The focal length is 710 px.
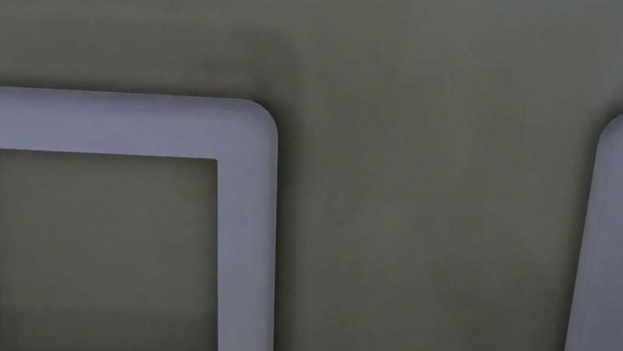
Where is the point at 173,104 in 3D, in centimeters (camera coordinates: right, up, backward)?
(-3.0, 1.5, -15.8)

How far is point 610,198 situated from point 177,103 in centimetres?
10.0

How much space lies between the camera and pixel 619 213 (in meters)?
0.158

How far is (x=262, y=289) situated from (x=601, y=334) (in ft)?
0.271

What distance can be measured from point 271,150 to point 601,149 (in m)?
0.076

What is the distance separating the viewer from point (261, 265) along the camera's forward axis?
0.545ft

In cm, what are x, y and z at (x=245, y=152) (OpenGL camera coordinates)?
(-1.4, 0.5, -15.8)

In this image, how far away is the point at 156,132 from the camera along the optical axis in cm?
15.8

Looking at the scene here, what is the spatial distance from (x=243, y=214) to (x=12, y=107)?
5.4 centimetres

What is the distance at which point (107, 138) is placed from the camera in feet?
0.519

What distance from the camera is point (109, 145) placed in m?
0.159

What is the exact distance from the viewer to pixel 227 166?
15.9cm

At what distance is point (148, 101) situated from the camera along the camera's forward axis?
0.519 feet

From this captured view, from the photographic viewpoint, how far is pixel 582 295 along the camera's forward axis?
167mm

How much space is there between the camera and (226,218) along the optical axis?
16.2cm

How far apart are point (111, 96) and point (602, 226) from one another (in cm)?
11.5

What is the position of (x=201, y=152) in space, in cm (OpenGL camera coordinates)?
(-2.4, 0.5, -15.8)

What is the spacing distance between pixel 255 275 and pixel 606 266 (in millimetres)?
82
